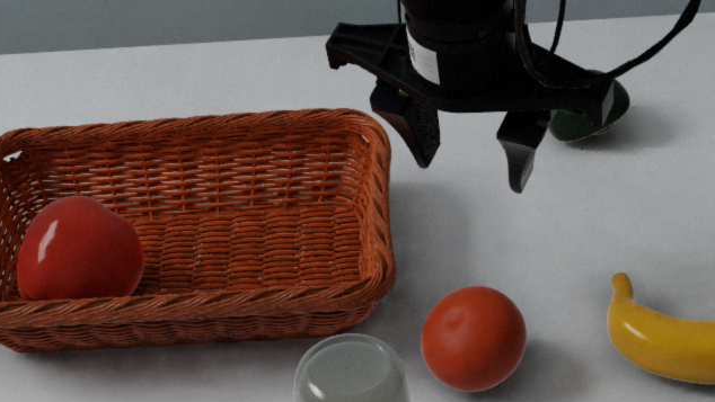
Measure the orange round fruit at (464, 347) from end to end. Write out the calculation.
Real span ≈ 6.4 cm
Opposite edges: (435, 377), (511, 300)
Span in the image = √((511 − 435)² + (377 − 300)²) = 108 px
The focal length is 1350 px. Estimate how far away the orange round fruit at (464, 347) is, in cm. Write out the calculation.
Depth = focal length × real span / span in the image = 1350 × 6.4 / 108 = 80.0 cm
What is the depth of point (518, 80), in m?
0.736
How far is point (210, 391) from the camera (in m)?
0.845
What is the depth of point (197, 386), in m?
0.849
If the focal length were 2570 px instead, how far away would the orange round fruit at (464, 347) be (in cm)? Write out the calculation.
Depth = focal length × real span / span in the image = 2570 × 6.4 / 108 = 152.3 cm
